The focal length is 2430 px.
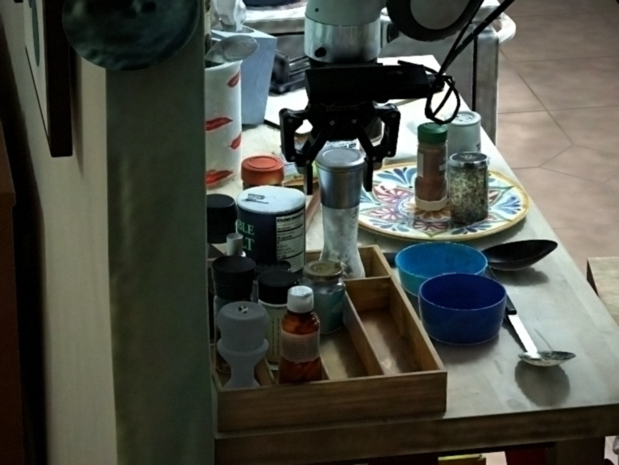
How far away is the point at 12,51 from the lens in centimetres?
423.9

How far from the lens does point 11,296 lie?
12.207 feet

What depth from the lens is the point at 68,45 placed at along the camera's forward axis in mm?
2816

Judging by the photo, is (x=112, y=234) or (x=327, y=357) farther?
(x=327, y=357)

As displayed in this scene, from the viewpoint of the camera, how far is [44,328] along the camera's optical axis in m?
3.77

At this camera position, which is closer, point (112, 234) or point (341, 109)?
point (112, 234)

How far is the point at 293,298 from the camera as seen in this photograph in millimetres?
2706

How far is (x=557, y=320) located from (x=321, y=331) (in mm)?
299

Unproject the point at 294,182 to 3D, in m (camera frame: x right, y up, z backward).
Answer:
(-0.021, 0.069, -3.371)

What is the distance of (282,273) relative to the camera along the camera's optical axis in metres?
2.84

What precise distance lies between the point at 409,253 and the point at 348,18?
43.5 centimetres

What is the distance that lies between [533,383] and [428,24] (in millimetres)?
456

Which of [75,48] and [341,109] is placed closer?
[75,48]

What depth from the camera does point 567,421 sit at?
110.18 inches

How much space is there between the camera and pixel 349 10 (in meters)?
2.77

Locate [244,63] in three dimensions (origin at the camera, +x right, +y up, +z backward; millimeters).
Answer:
(-95, 246, -3542)

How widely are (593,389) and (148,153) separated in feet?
2.07

